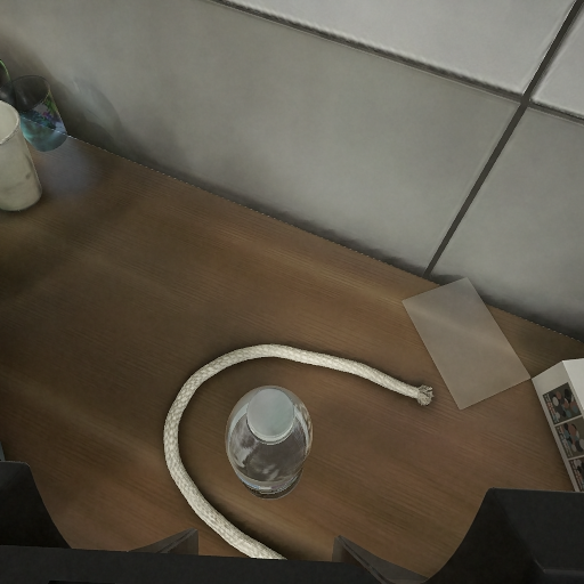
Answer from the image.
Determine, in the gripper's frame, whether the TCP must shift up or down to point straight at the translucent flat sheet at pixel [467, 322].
down

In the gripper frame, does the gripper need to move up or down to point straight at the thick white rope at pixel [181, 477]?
down

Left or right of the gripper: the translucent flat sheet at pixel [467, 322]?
right

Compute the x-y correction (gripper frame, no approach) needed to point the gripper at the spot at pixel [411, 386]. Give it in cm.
right 13.0 centimetres, down 12.3 centimetres

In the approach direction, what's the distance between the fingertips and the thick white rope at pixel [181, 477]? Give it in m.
0.210 metres

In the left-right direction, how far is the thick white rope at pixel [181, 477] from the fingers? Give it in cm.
left 9.5 centimetres

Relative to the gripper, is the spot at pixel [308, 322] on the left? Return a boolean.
false

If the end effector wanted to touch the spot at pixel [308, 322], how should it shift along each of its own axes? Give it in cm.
right 2.5 centimetres, down 7.9 centimetres, forward 35.0 centimetres

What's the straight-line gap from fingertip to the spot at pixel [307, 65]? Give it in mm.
403 millimetres

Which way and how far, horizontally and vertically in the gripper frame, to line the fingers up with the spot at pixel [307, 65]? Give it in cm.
right 2.0 centimetres, up 18.4 centimetres

